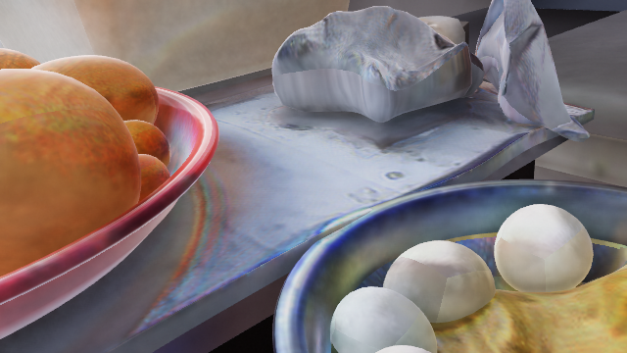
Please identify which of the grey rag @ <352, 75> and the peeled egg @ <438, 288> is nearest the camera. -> peeled egg
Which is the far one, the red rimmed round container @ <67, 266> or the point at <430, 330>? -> point at <430, 330>
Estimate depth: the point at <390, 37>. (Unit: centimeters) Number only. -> 43.7
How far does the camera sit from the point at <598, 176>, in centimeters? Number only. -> 210.2
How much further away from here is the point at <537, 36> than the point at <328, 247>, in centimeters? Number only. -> 15.0
